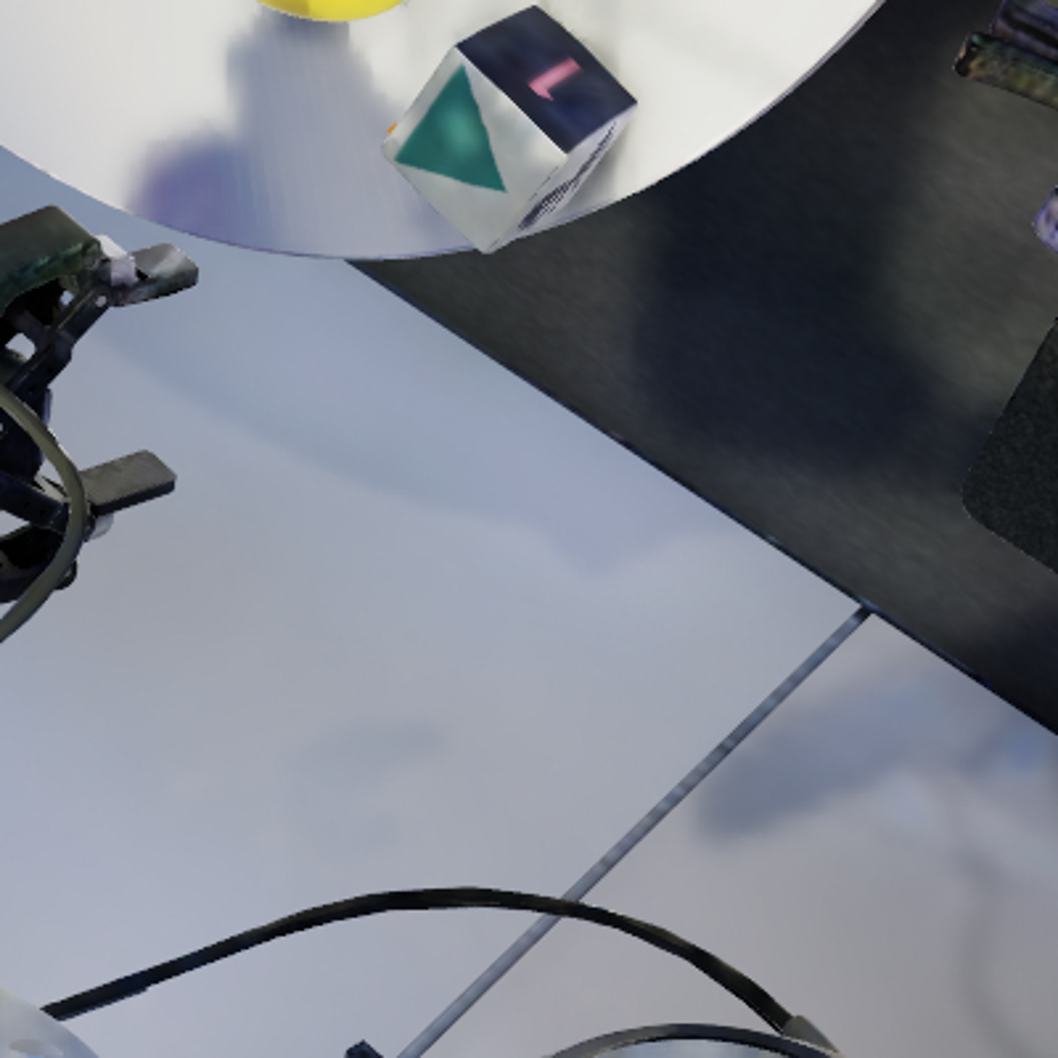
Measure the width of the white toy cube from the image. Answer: about 10.7 centimetres
